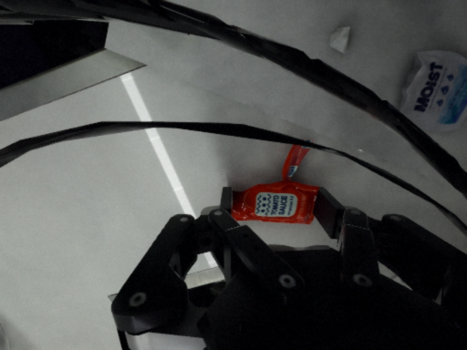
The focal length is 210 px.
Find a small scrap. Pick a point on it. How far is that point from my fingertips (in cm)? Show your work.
Where the fingertips would meet: at (270, 195), depth ≈ 17.1 cm
Small scrap: at (337, 37), depth ≈ 13.5 cm
Ahead = object depth − fingertip depth = 13.5 − 17.1 = -3.6 cm
Right of the fingertips ≈ 3.6 cm
Down from the fingertips ≈ -10.5 cm
Distance = √(ahead² + right² + down²) = √((-3.6)² + 3.6² + (-10.5)²) = 11.7 cm
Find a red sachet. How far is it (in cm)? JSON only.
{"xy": [268, 208], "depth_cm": 16.2}
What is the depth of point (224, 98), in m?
0.152
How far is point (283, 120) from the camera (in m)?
0.158
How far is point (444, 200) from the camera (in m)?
0.184
